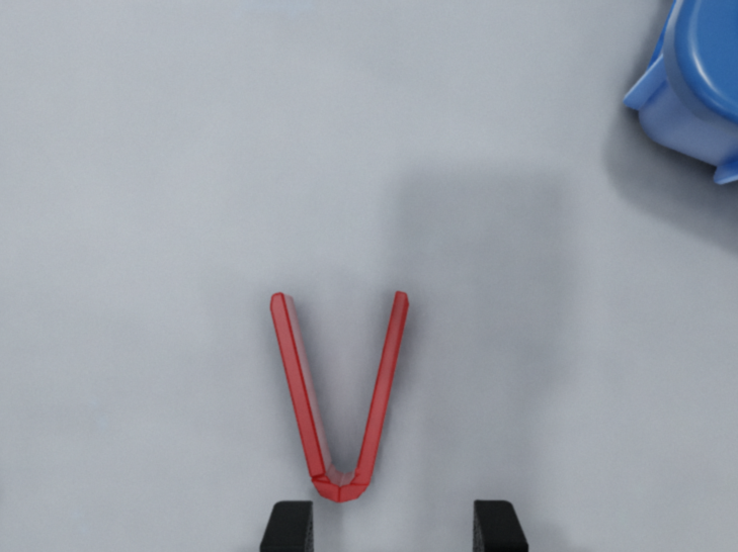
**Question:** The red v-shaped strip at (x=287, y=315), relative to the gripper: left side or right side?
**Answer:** left

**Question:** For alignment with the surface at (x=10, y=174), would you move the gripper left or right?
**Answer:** left

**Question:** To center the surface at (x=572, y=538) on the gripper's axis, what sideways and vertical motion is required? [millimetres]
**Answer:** right by 47 mm / down by 21 mm

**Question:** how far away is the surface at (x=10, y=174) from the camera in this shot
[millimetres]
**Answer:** ~212 mm

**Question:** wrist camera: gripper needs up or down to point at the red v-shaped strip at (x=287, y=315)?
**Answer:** up

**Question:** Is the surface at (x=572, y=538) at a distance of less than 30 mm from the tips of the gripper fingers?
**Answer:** no

